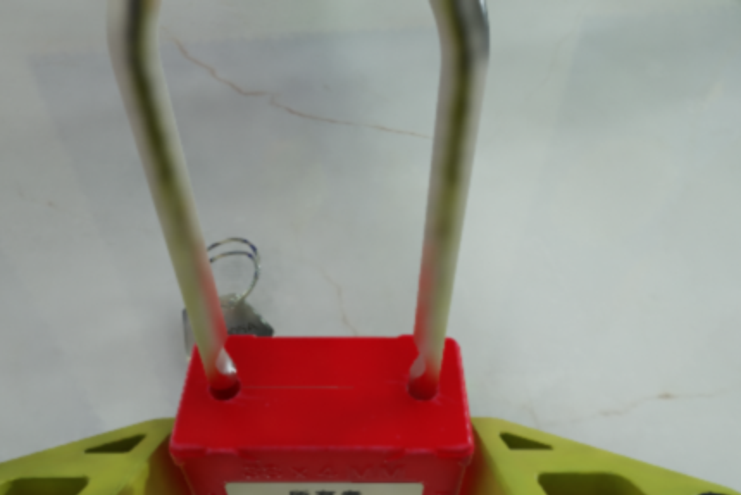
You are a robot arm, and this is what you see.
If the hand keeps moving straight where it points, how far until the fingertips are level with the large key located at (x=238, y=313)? 6.5 centimeters.
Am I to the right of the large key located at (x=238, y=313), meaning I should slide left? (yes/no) Yes.
